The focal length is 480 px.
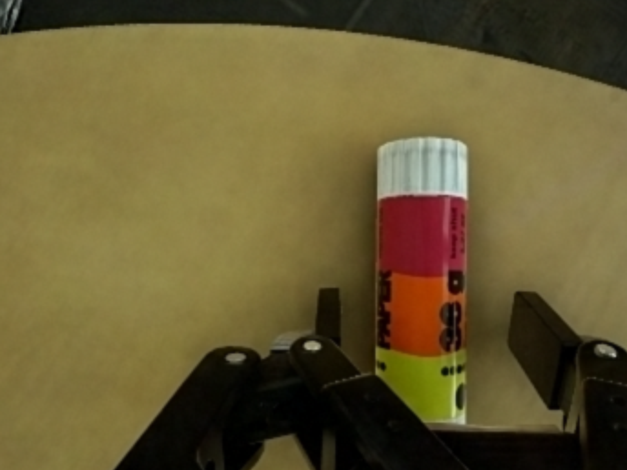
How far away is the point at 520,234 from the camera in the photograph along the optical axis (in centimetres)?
17.2

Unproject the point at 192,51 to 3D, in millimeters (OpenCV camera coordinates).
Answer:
(-43, -65, 180)

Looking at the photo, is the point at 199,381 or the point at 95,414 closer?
the point at 199,381

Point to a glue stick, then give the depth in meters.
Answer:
(425, 270), 0.143 meters

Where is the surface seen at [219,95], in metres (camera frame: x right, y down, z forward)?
(-0.033, -0.050, 0.178)

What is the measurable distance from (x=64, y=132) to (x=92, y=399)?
0.10 m

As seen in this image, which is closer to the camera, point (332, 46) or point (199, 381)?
point (199, 381)

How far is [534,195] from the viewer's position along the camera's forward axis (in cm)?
17.3

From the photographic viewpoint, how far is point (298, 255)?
17.3 centimetres

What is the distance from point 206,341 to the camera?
0.17 meters

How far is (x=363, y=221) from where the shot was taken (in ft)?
0.57

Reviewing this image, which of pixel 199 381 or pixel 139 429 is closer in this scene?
pixel 199 381

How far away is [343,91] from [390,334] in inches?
3.50

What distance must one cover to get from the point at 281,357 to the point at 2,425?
0.12m

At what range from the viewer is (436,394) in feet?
0.46

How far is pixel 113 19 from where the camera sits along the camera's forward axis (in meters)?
0.94

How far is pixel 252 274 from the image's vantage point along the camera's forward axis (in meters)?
0.17

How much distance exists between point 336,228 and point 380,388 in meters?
0.09
